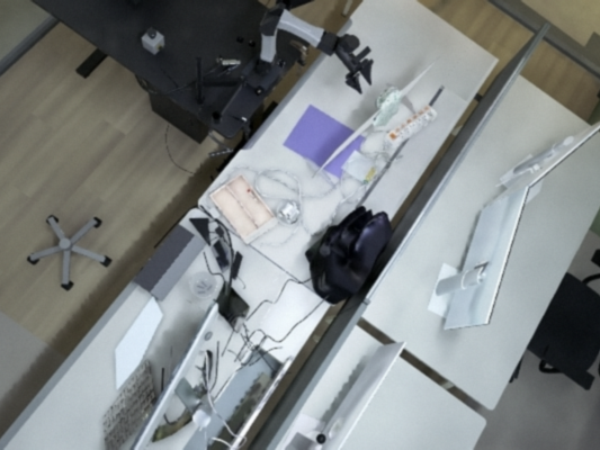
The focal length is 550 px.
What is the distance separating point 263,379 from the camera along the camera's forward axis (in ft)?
7.58

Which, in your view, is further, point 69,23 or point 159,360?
point 69,23

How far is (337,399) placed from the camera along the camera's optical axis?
7.598 feet

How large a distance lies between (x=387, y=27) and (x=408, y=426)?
196.2 centimetres

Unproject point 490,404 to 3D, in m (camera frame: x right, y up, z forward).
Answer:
(0.845, -0.797, 2.415)

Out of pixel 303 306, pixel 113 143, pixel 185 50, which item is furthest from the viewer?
pixel 113 143

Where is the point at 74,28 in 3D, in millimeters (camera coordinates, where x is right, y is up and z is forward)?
(-1039, 907, 2535)

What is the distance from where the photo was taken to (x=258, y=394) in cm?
229.2

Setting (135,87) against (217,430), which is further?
(135,87)

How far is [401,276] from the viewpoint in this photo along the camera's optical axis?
2504mm

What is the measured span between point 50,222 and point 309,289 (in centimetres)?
150.5

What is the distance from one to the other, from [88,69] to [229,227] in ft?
5.02

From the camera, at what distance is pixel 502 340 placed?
2.50 m

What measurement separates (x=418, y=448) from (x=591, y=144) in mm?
1802

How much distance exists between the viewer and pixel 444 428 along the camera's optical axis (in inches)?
92.78

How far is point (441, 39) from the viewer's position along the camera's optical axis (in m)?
2.88

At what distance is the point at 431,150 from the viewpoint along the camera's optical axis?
2.70m
